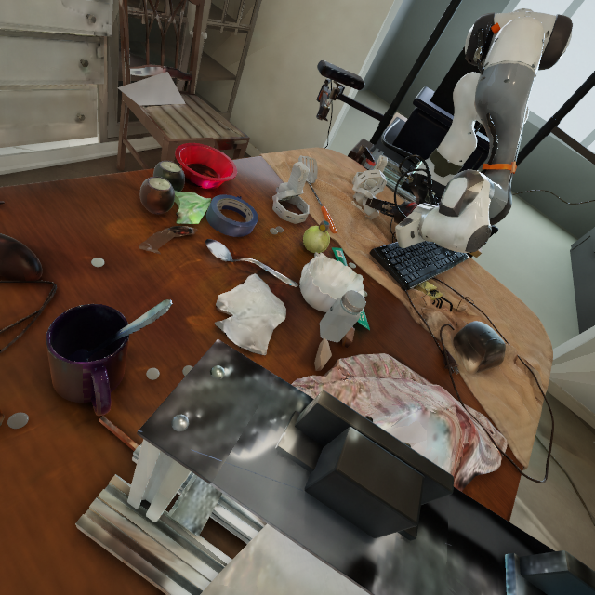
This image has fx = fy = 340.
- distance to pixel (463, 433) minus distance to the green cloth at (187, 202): -7.1 in
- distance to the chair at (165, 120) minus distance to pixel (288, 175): 22.4 in
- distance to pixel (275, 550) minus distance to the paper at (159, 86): -50.3 in
